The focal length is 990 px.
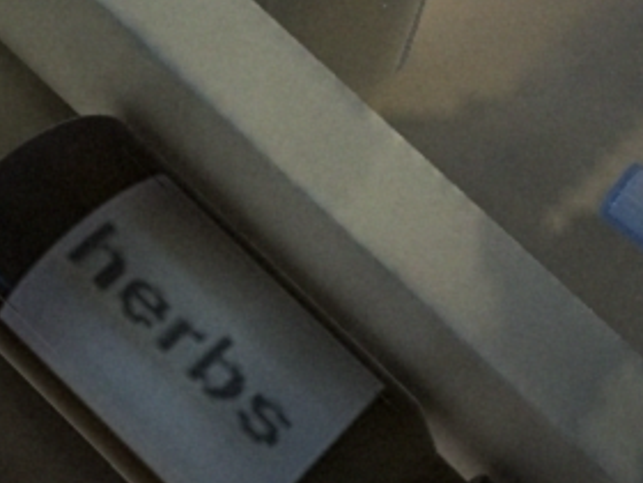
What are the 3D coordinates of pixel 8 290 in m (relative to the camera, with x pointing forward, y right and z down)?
(0.164, -0.048, 0.007)

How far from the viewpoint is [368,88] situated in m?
0.218

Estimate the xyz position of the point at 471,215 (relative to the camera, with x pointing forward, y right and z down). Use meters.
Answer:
(0.134, 0.021, -0.004)

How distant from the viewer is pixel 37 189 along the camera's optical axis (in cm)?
16.4

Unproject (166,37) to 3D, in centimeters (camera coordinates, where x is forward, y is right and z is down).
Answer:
(13.8, -2.1, -2.8)

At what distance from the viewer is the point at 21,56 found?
210 mm

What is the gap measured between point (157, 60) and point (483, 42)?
105mm

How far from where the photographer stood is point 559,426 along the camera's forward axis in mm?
127

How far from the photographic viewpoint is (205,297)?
6.35 inches

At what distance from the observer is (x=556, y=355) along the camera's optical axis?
130 mm

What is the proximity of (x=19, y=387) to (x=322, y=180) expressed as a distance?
0.091 metres

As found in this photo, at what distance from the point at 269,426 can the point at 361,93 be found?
3.48 inches

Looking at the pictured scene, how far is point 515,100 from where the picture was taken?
22.0cm

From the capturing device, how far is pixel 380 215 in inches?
5.24

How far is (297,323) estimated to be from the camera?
0.165 metres
